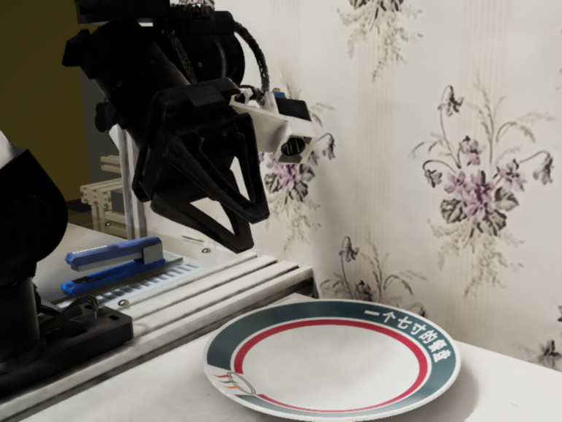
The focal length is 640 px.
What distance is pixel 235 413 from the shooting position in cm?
41.8

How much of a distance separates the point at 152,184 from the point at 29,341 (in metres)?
0.14

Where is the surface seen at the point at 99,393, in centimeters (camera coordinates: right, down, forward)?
(-12.7, 12.8, 44.8)

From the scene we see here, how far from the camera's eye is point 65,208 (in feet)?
1.50

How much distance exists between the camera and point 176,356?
0.50 m

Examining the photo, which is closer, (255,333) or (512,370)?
(512,370)

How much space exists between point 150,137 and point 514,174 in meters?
0.29

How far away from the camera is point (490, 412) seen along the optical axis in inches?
16.13

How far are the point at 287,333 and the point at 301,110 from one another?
0.594ft

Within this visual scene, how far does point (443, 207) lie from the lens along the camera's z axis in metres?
0.57

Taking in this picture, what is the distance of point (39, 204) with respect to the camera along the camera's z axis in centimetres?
43.6

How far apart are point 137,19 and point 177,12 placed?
36 mm

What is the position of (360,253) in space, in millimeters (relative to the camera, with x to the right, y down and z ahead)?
(79, 42, 637)

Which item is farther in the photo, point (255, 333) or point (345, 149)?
point (345, 149)

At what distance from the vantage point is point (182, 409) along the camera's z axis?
0.42 m

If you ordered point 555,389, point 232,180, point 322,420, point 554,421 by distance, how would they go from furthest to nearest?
point 232,180 > point 555,389 > point 554,421 > point 322,420

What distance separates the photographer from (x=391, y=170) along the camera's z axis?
0.60 meters
